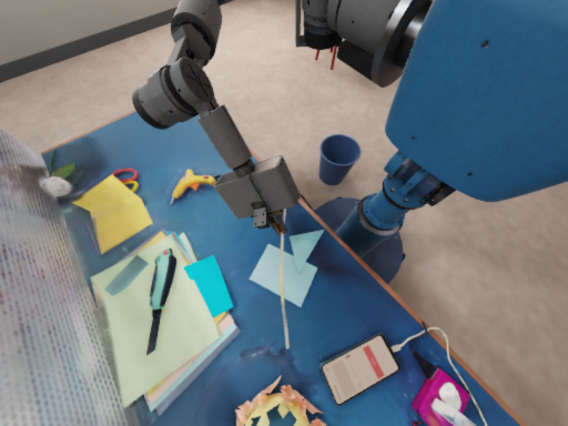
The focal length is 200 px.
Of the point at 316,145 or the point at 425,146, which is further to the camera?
the point at 316,145

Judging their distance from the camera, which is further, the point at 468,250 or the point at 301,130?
the point at 301,130

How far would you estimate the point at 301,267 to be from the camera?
1.690 feet

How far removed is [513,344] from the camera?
3.517 feet

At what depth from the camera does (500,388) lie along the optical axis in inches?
39.07

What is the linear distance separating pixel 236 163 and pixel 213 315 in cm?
36.9

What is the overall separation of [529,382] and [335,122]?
2.04 metres

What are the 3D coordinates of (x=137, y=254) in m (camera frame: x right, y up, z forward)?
(-0.397, -0.112, 0.527)

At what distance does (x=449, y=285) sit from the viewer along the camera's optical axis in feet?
3.94

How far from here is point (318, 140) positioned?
171.2cm

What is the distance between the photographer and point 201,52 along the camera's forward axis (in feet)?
1.08

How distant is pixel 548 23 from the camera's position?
0.620 feet

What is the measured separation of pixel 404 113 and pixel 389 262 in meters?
0.83

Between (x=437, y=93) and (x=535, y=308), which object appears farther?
(x=535, y=308)

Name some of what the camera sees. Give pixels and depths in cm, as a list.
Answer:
- green paper sheet (184, 316): 46.3 cm
- white ball (53, 183): 58.2 cm
- yellow hot glue gun (196, 180): 61.4 cm
- yellow paper sheet (124, 215): 57.9 cm
- phone (345, 384): 41.0 cm
- yellow paper crown (287, 401): 37.7 cm

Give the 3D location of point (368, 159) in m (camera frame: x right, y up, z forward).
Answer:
(0.705, 0.447, 1.621)

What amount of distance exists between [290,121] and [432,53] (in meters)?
1.67

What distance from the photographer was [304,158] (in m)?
1.63
